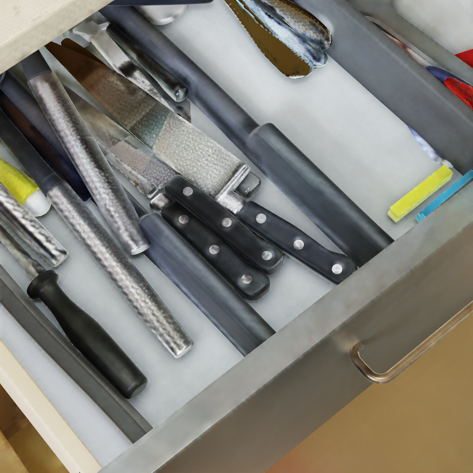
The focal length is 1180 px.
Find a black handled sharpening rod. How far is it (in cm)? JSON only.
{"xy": [91, 348], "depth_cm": 80.9}
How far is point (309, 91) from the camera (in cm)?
92.6
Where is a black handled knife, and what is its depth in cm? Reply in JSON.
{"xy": [157, 132], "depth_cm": 89.1}
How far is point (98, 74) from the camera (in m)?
0.903
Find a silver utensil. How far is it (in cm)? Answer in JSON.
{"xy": [44, 178], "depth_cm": 86.4}
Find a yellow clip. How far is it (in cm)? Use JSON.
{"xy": [418, 197], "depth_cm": 86.3}
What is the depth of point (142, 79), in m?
0.929
